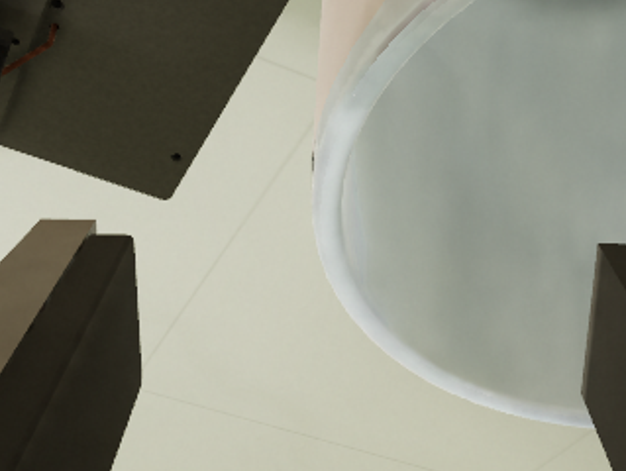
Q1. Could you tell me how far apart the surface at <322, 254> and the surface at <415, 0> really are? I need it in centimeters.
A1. roughly 3.5 centimeters

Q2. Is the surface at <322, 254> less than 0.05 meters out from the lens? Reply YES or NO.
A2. NO

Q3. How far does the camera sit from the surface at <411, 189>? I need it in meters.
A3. About 0.155 meters.

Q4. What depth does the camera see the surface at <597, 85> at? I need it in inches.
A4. That's 7.4 inches.

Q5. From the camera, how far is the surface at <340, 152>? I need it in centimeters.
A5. It's 11.1 centimeters away.

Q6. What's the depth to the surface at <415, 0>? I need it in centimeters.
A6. 9.9 centimeters or so.

